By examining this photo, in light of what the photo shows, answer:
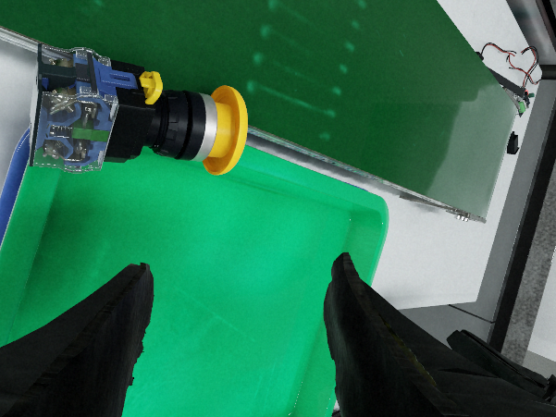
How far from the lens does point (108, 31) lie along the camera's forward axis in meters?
0.14

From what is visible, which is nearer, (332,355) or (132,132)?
(332,355)

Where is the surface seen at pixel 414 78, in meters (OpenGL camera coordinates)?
(0.107, 0.104, -0.317)

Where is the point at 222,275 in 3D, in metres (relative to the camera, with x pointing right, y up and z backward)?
(-0.040, -0.047, -0.287)

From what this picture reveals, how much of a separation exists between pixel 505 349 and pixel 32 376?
0.92 m

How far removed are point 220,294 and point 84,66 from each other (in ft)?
0.65

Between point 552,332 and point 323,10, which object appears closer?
point 323,10

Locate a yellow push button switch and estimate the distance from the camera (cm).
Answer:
(89,112), 12.1 cm

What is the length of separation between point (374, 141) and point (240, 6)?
0.15 metres

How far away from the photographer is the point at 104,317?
7.6 cm

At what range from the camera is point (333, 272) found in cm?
11.2

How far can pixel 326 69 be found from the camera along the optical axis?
0.784 ft

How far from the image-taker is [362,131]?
283 mm

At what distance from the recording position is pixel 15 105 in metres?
0.18

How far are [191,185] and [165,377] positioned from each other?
131 mm

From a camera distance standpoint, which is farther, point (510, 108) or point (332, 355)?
point (510, 108)

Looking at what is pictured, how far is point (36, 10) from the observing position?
122 mm

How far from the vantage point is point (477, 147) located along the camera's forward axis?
0.45 meters
